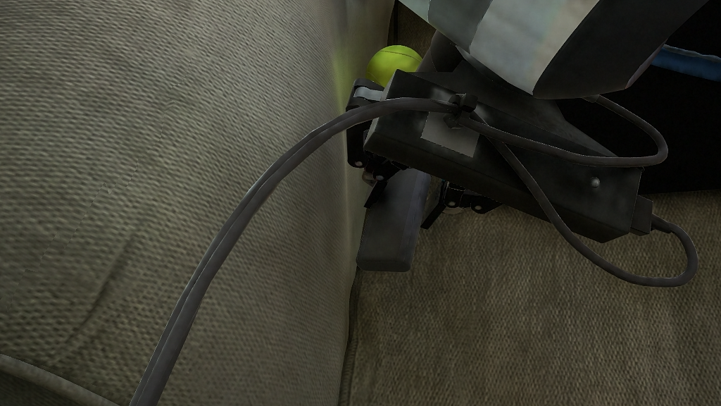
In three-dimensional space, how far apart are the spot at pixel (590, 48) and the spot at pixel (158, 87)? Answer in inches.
9.0

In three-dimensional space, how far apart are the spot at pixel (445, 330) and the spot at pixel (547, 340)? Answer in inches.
3.0

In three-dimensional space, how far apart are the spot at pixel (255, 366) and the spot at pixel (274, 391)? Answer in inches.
1.0

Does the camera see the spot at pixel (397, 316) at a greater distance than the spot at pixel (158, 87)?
Yes.

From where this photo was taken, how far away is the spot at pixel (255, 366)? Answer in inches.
14.1

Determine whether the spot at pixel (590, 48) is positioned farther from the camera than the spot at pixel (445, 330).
No.

